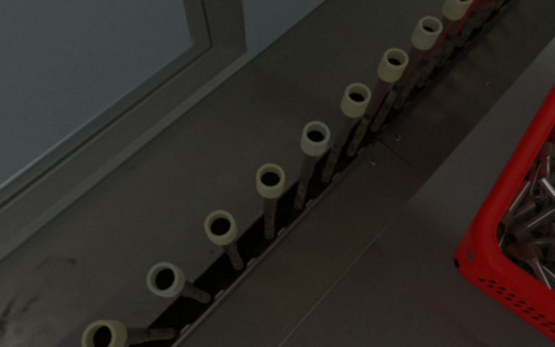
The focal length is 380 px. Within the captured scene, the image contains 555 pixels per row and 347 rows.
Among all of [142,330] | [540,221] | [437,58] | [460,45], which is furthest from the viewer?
[460,45]

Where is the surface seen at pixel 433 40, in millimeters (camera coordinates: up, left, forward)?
(120, -141, 343)

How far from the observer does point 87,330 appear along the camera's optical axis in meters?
0.24

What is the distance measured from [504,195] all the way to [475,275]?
150 mm

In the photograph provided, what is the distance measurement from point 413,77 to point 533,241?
10.88 inches

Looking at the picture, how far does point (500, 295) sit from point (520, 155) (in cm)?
21.1

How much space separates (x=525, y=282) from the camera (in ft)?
1.39

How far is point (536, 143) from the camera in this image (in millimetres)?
489

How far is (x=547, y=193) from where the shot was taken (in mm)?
542

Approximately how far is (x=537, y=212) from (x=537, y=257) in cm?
9.7

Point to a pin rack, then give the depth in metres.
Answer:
(478, 19), 0.522 metres

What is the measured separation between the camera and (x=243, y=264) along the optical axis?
17.48 inches

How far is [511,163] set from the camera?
48.1 centimetres

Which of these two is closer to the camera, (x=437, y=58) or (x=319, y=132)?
(x=319, y=132)

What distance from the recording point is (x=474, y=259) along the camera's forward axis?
519mm

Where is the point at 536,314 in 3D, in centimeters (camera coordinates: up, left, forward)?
(-19.4, -35.5, 52.0)

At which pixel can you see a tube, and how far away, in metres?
[394, 71], 0.324 metres

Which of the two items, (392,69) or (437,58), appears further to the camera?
(437,58)

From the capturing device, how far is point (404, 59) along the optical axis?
32.6 cm
